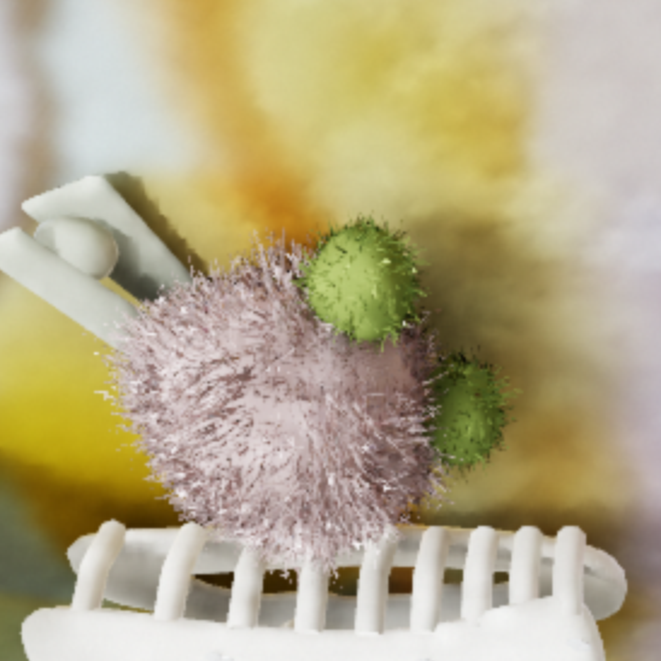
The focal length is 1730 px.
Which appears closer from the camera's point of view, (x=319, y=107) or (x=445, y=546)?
(x=319, y=107)

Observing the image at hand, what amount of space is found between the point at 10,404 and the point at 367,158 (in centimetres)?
6.4

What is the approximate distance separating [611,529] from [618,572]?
0.014 metres

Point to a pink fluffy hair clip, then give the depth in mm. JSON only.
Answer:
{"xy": [268, 447], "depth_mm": 185}

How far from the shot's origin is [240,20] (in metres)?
0.175

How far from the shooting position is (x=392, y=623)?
24.2cm

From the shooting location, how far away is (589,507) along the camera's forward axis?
231 millimetres

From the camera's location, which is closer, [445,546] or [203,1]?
[203,1]

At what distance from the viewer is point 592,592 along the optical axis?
22.6 cm

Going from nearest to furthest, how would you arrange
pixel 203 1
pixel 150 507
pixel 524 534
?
pixel 203 1 < pixel 524 534 < pixel 150 507

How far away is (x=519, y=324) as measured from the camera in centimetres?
20.7

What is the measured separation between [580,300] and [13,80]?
69 millimetres

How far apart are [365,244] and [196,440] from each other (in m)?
0.028

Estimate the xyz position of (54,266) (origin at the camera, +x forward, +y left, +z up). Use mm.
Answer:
(191, 30, 7)

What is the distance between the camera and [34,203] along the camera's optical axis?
19.1 centimetres

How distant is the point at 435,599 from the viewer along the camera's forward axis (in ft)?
0.703

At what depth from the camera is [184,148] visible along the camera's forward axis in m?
0.188

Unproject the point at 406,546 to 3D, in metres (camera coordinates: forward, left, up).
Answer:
(0.226, -0.010, -0.028)
